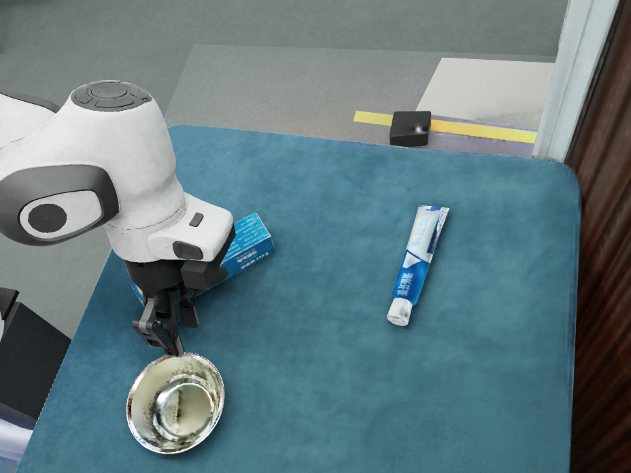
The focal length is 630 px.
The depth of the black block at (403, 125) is 186.0 centimetres.
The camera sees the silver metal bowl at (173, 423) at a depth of 82.6 centimetres.
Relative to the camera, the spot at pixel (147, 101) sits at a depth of 58.3 centimetres.
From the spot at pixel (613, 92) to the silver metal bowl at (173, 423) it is 68.4 centimetres.
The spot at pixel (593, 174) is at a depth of 85.3 centimetres.
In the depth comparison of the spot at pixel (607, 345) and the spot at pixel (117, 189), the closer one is the spot at pixel (117, 189).
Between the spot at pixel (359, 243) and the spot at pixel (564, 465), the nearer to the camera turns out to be the spot at pixel (564, 465).
